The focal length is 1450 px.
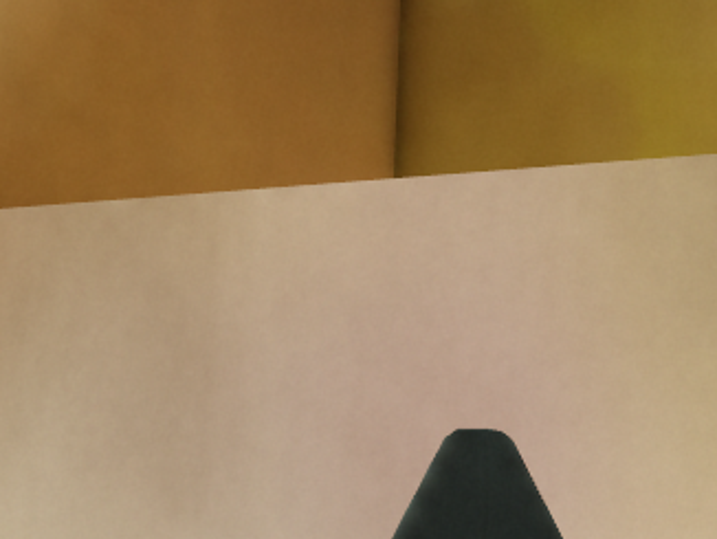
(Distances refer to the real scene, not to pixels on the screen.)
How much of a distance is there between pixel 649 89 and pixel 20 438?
0.38 metres

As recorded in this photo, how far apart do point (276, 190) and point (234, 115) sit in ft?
0.76

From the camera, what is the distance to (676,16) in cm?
64.9

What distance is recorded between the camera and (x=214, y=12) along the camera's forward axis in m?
0.55

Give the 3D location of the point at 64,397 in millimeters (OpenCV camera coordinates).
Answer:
(-68, 29, 348)

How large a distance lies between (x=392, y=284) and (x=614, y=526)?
72mm

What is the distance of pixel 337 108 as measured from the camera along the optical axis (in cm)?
64.2

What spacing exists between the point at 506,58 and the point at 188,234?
0.37 m

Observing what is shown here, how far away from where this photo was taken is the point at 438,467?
10.0cm

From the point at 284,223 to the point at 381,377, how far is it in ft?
0.14

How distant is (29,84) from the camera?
44.9 centimetres

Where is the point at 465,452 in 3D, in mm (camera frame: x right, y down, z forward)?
(8, 13, 102)

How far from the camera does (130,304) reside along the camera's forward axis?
13.59 inches

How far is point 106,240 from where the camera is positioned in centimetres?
35.2

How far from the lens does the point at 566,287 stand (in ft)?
0.98

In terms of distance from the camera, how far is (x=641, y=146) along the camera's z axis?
0.64 metres

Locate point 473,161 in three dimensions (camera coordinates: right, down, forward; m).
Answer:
(0.054, -0.051, 0.678)
